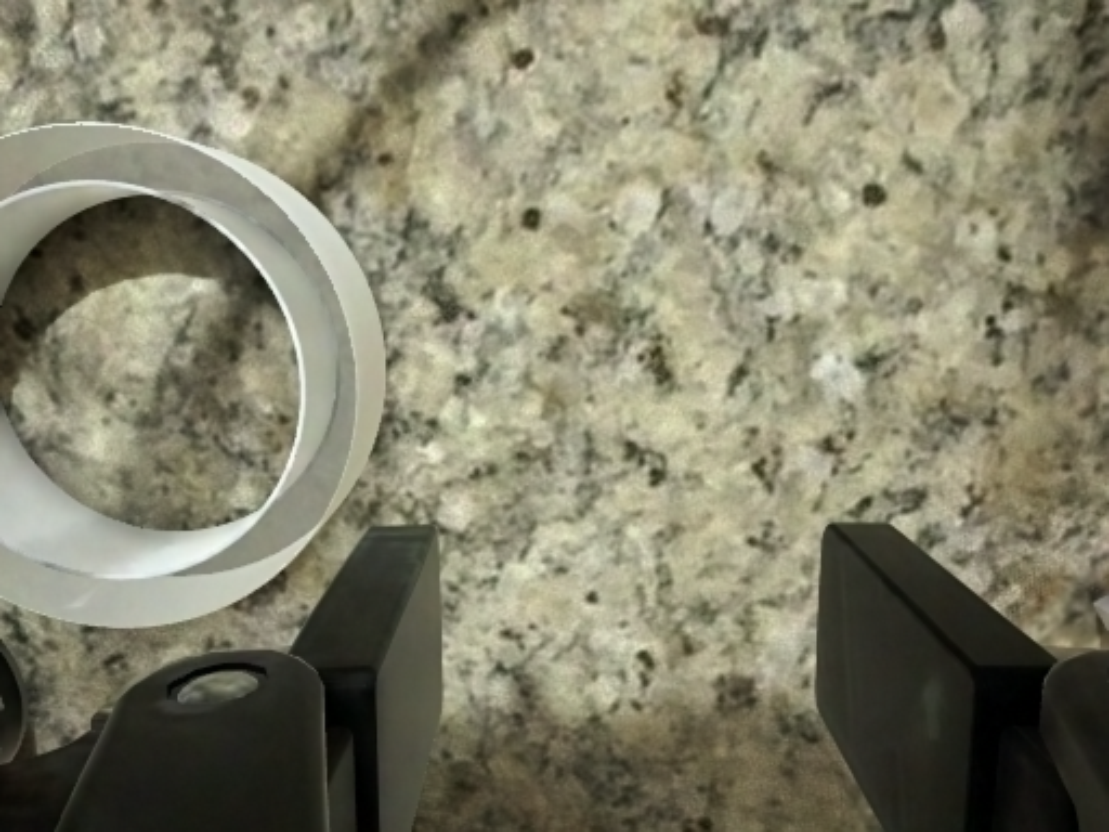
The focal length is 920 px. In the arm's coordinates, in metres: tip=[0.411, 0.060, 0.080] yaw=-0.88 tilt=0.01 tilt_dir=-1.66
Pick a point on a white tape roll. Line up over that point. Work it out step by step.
White tape roll: pixel (209, 575)
Where the gripper would land: (586, 417)
Gap right in the picture: about -0.077 m
Gap up in the picture: about -0.026 m
Picture right, in the arm's axes = (cos(yaw), sin(yaw)) = (cos(-0.88), sin(-0.88)) = (0.637, -0.771)
Picture up, in the arm's axes = (-sin(yaw), cos(yaw)) = (0.771, 0.637)
Move = gap right * picture right + gap up * picture up = -0.077 * (0.637, -0.771) + (-0.026) * (0.771, 0.637) = (-0.069, 0.043) m
New position = tip + move = (0.411, 0.060) + (-0.069, 0.043) = (0.342, 0.103) m
Length of the move = sqrt((-0.069)^2 + 0.043^2) = 0.081 m
Lined up already (within 0.02 m)? 0.081 >= 0.02, so no
